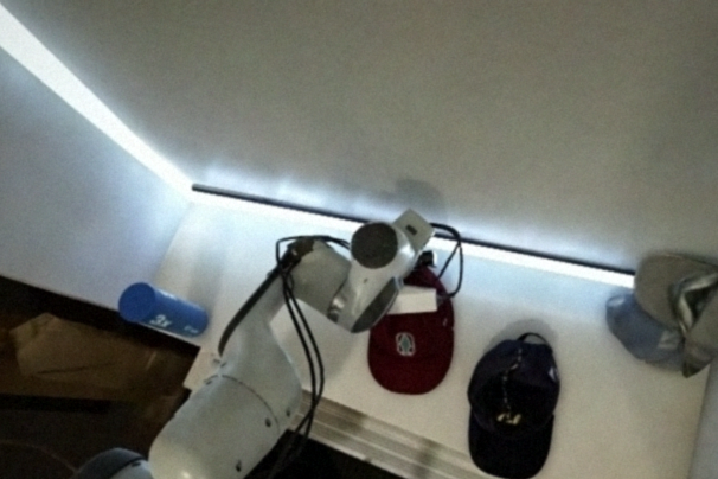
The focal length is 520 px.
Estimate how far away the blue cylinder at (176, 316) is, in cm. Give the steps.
Physical size ≈ 7.1 cm
Endpoints: (170, 332), (183, 300)
Apparent size = sqrt((183 - 170)^2 + (332 - 300)^2) = 35 px
Distance from the camera = focal length * physical size / apparent size = 520 * 7.1 / 35 = 105.5 cm
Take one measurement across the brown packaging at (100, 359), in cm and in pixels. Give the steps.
Physical size ≈ 15.6 cm
Endpoints: (96, 386), (105, 330)
Apparent size = sqrt((105 - 96)^2 + (386 - 330)^2) = 57 px
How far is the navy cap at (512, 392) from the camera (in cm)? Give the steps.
Physical size ≈ 27.9 cm
Endpoints: (498, 477), (523, 334)
Apparent size = sqrt((523 - 498)^2 + (477 - 334)^2) = 145 px
Distance from the camera = focal length * physical size / apparent size = 520 * 27.9 / 145 = 100.1 cm
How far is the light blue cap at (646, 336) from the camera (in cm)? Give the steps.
Physical size ≈ 19.1 cm
Endpoints: (606, 301), (682, 367)
Apparent size = sqrt((682 - 606)^2 + (367 - 301)^2) = 101 px
Distance from the camera = focal length * physical size / apparent size = 520 * 19.1 / 101 = 98.3 cm
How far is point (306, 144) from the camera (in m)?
0.873
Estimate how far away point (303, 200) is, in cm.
116.6
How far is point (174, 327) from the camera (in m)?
1.091
